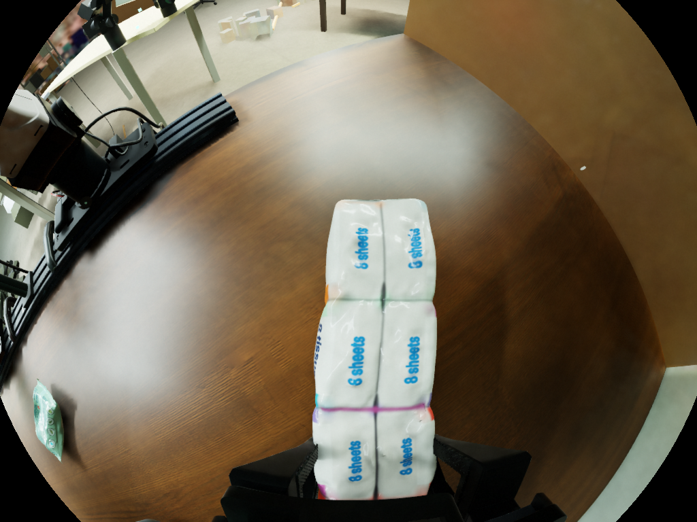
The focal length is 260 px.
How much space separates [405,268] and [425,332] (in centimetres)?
3.1

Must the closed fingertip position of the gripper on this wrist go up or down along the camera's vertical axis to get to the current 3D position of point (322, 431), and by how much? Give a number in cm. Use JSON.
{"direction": "up", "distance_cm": 2.5}

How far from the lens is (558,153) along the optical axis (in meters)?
0.271

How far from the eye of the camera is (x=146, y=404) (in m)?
0.174

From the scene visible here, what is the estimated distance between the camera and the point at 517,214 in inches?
9.35

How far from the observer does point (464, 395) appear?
0.187 metres

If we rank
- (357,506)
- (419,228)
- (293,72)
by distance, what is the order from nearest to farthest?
(357,506)
(419,228)
(293,72)

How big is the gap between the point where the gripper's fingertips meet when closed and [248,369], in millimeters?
119

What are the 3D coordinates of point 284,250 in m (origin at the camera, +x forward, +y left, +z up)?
(0.221, 0.056, 0.009)

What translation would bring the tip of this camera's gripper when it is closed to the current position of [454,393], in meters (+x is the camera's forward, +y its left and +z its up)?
(0.062, -0.077, -0.008)

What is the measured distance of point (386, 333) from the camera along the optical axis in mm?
113

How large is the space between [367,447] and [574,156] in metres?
0.424

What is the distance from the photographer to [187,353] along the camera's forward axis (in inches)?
7.56

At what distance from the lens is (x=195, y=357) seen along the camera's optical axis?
19.1 centimetres

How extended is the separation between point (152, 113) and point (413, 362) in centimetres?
157.0

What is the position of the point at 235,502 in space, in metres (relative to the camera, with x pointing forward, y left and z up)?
(0.046, 0.033, -0.071)

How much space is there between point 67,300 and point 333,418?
0.389 m

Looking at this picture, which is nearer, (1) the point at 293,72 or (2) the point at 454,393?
(2) the point at 454,393

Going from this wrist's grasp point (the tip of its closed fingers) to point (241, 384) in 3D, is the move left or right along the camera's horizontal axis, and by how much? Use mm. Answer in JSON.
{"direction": "left", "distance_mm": 104}

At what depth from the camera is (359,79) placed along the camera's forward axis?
292 mm

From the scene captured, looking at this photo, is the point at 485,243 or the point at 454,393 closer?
the point at 454,393

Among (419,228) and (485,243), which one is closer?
(419,228)

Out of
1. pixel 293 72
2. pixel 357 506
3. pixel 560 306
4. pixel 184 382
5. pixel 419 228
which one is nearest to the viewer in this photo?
pixel 357 506

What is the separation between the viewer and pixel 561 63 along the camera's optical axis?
0.577 feet

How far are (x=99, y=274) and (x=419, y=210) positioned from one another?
1.158 feet

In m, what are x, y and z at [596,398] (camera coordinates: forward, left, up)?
(0.175, -0.302, -0.168)

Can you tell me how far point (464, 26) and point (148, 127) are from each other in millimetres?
468
